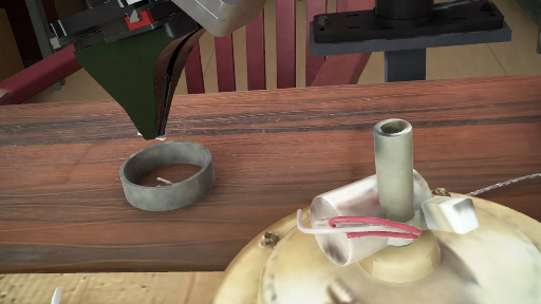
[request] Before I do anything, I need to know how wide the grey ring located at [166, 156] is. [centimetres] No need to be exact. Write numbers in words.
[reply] seven centimetres
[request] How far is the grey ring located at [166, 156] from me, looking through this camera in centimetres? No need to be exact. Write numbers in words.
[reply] fifty-one centimetres
